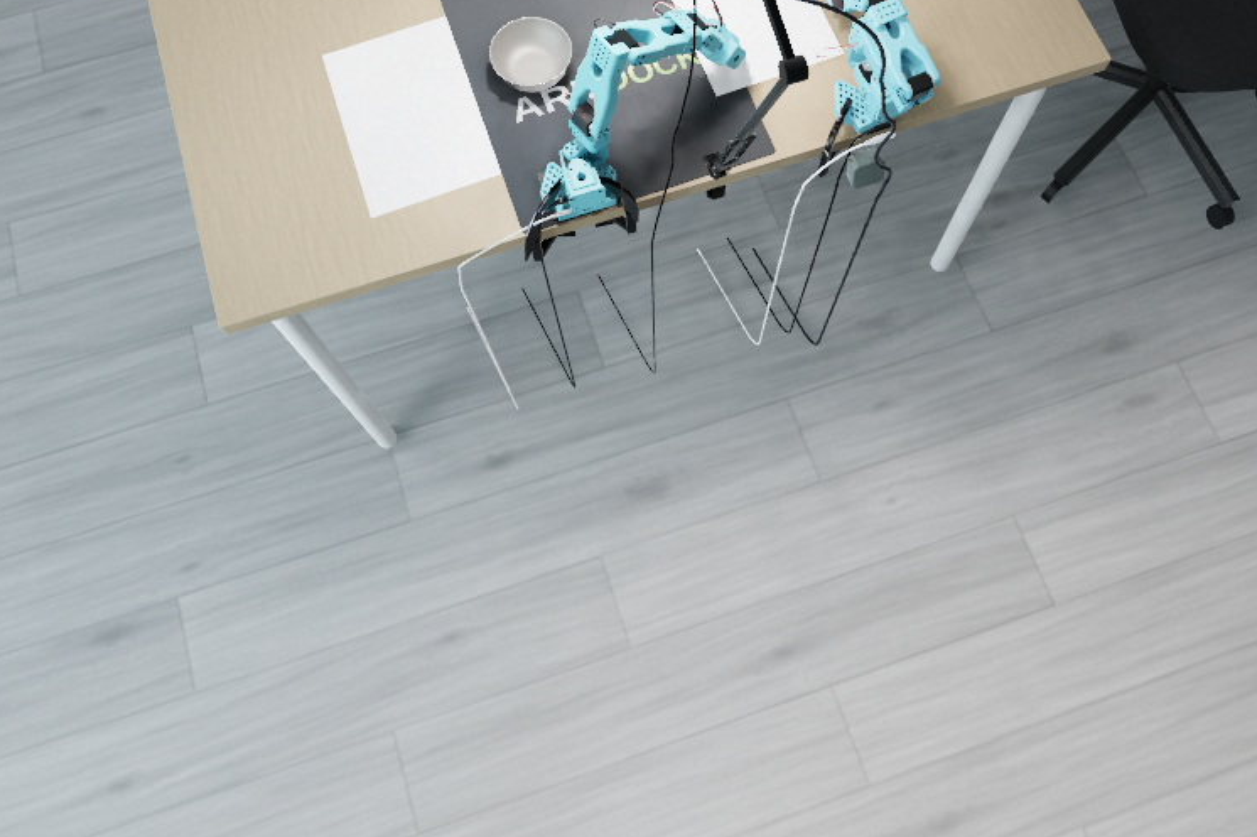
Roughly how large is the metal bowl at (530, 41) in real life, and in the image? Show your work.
Physical size: about 11.4 cm
Opposite edges: (495, 35), (565, 70)
Size in pixels = sqrt((565 - 495)^2 + (70 - 35)^2) = 78 px
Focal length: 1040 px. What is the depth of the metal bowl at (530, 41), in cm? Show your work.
Distance = focal length * physical size / size in pixels = 1040 * 11.4 / 78 = 152.0 cm
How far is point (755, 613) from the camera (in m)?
2.029
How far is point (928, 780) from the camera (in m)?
1.927
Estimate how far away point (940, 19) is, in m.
1.599
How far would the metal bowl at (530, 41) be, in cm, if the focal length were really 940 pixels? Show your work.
Distance = focal length * physical size / size in pixels = 940 * 11.4 / 78 = 137.4 cm
